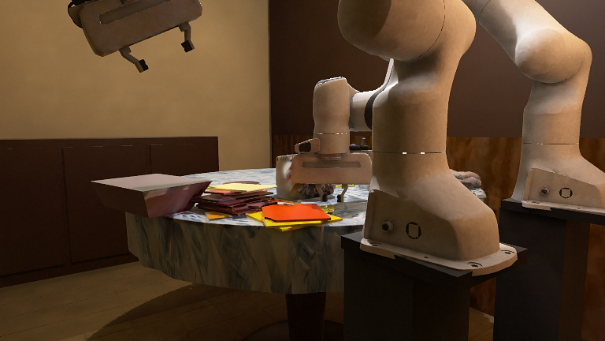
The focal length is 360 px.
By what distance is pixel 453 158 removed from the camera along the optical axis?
1.814m

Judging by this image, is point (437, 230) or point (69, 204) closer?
point (437, 230)

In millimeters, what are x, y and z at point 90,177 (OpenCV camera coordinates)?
(-1319, 46, 2240)

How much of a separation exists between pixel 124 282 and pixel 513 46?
220.7 cm

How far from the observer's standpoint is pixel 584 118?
135.7 cm

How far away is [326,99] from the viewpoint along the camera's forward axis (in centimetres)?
82.4

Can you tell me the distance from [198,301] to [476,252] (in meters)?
1.705

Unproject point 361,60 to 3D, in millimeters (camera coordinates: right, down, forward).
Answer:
(374, -700, 2297)

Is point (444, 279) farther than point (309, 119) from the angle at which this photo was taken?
No

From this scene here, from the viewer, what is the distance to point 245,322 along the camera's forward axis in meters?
1.665

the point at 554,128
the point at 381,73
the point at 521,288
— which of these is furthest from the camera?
the point at 381,73

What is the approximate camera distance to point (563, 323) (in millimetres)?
803

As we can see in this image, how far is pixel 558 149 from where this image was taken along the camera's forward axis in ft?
2.595

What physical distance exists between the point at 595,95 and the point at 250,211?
4.440ft

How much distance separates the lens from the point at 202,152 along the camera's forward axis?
262.8 cm

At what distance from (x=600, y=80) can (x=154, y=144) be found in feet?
7.796

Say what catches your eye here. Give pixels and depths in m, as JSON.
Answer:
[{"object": "tapered box", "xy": [131, 197], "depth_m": 0.785}, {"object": "cream tile", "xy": [226, 187], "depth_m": 0.887}, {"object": "lemon yellow tile", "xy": [285, 224], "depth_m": 0.682}]

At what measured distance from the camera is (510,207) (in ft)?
2.767
